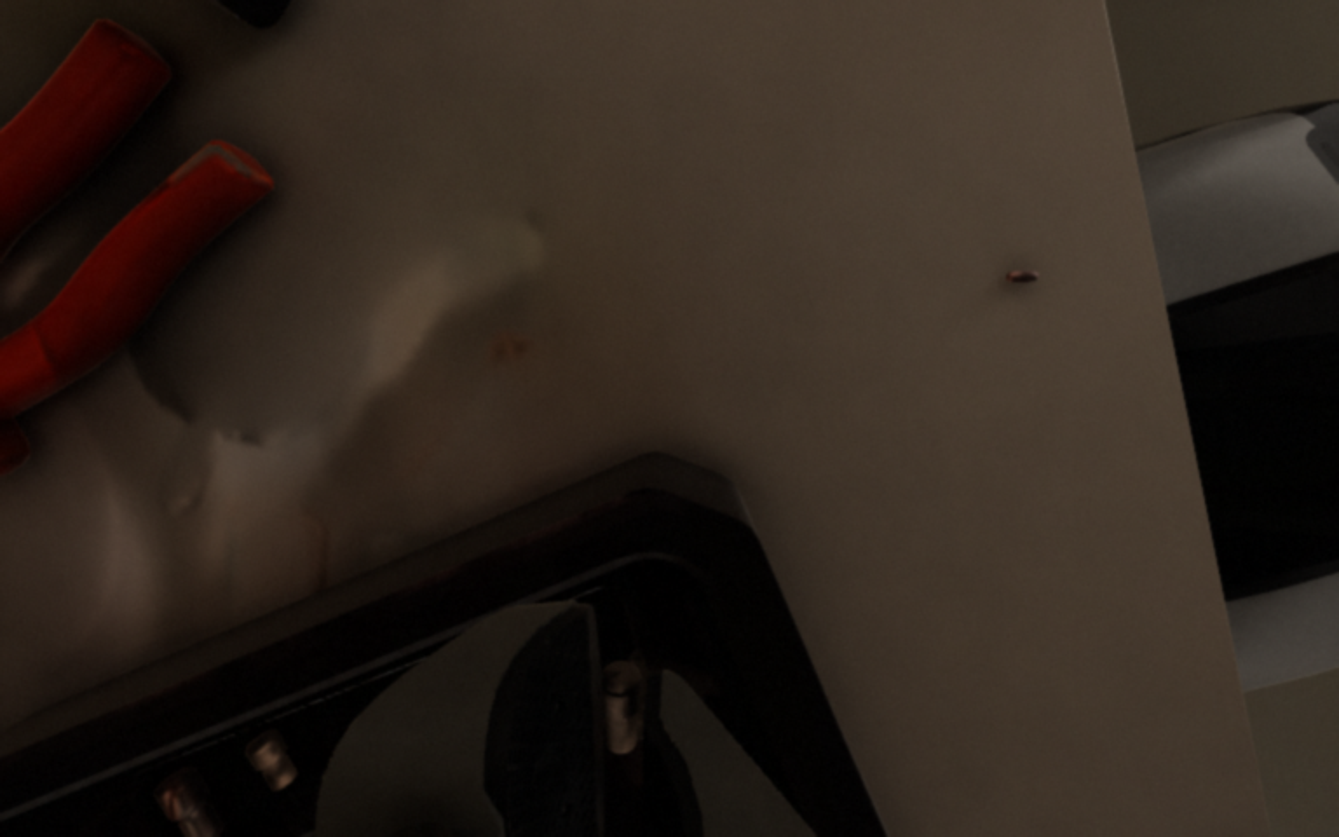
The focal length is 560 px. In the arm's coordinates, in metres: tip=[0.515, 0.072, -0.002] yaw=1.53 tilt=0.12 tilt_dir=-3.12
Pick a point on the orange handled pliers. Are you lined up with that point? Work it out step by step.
Orange handled pliers: at (126, 264)
Spot straight below the gripper: (639, 603)
Error right in the image: about -0.136 m
Error up in the image: about 0.085 m
Image right, in the arm's axes = (cos(yaw), sin(yaw)) = (cos(1.53), sin(1.53)) = (0.041, 0.999)
Image up, in the arm's axes = (-sin(yaw), cos(yaw)) = (-0.999, 0.041)
Move = error right * image right + error up * image up = -0.136 * (0.041, 0.999) + 0.085 * (-0.999, 0.041) = (-0.090, -0.132) m
Goal = tip + move = (0.515, 0.072) + (-0.090, -0.132) = (0.425, -0.060) m
Distance to move = sqrt((-0.090)^2 + (-0.132)^2) = 0.160 m
Lined up (within 0.02 m)? 0.160 >= 0.02, so no
